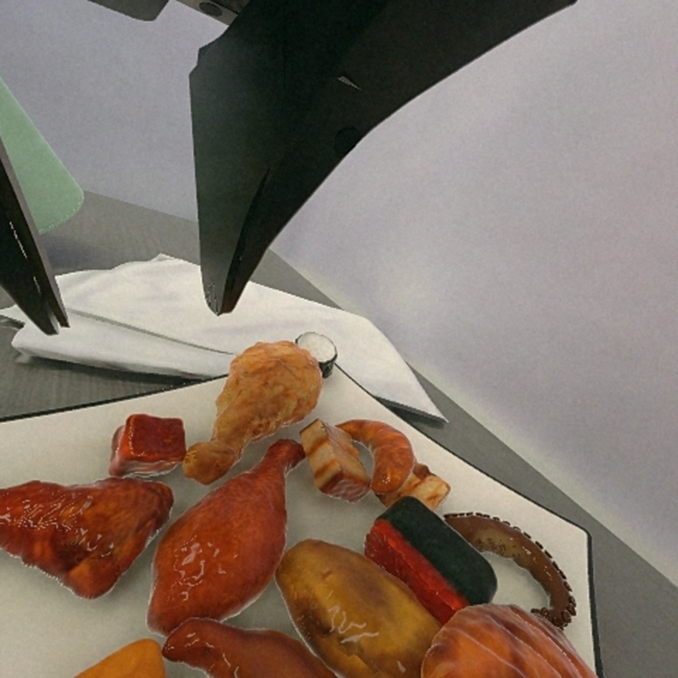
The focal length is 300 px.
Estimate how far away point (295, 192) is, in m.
0.075
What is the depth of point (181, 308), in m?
0.238
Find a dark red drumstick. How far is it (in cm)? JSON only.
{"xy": [115, 512], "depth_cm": 8.9}
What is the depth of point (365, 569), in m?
0.105
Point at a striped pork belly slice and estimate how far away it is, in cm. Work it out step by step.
Position in the image: (325, 448)
Edge pixels: (314, 421), (353, 504)
Size in the image = √((353 - 314)² + (504 - 421)²) = 92 px
True size ≈ 4.5 cm
Distance = focal length × true size / size in the image = 300 × 4.5 / 92 = 14.7 cm
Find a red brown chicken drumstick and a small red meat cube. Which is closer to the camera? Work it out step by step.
Red brown chicken drumstick: pixel (198, 577), depth ≈ 8.2 cm
Small red meat cube: pixel (141, 438), depth ≈ 11.2 cm
Compare the depths: 8.2 < 11.2
Closer to the camera: red brown chicken drumstick
